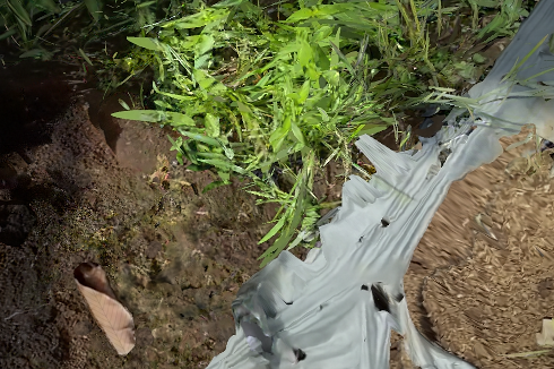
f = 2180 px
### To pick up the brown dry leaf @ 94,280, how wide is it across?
0.03 m

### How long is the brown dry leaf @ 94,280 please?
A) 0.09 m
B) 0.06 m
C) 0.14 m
A

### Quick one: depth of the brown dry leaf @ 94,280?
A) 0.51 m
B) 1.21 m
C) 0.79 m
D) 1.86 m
D

